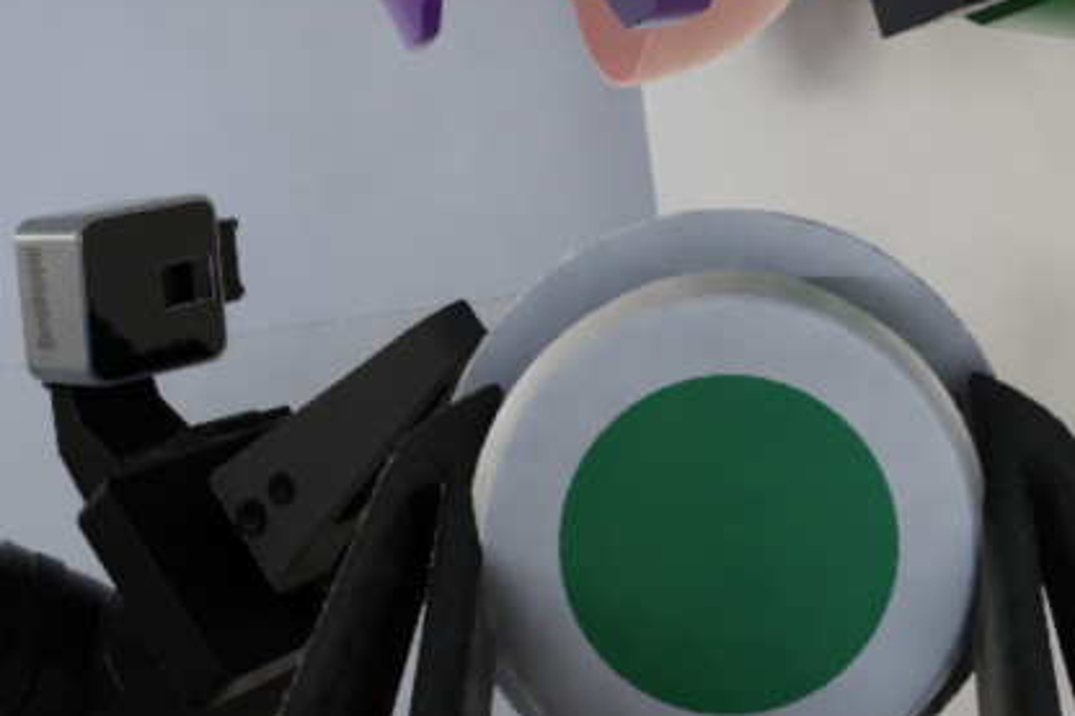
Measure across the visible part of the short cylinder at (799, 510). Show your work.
Physical size ≈ 3.6 cm
Endpoints: (473, 485), (981, 524)
Apparent size = sqrt((981 - 473)^2 + (524 - 485)^2) = 509 px
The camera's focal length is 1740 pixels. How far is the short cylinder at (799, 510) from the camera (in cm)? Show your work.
Depth = focal length * physical size / apparent size = 1740 * 3.6 / 509 = 12.3 cm
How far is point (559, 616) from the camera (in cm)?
12.2
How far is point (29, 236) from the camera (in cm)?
40.9
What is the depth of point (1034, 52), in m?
0.456
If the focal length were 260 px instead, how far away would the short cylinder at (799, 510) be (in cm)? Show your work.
Depth = focal length * physical size / apparent size = 260 * 3.6 / 509 = 1.8 cm
